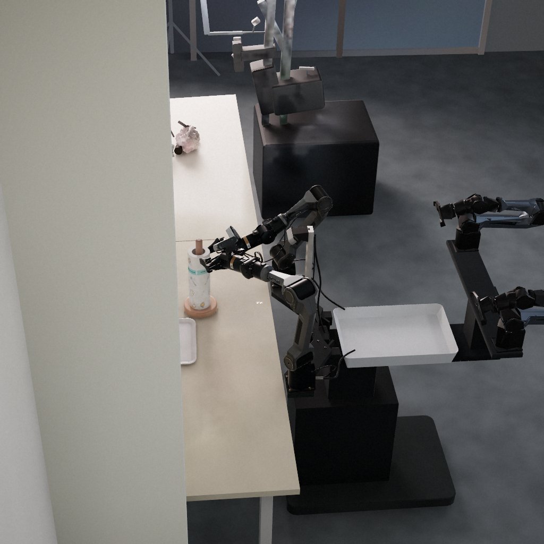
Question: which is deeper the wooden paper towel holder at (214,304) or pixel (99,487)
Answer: The wooden paper towel holder at (214,304)

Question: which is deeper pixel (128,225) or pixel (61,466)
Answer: Pixel (61,466)

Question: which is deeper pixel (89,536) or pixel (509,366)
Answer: Pixel (509,366)

